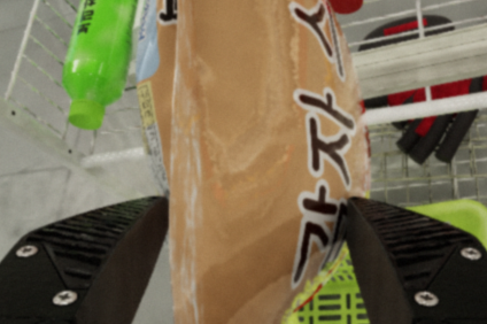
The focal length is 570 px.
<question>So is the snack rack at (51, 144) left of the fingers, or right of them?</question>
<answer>left</answer>
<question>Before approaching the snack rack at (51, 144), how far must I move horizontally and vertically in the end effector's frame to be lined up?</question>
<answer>left 197 millimetres, down 89 millimetres</answer>
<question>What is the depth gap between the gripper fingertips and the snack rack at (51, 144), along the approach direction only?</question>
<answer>314 millimetres</answer>
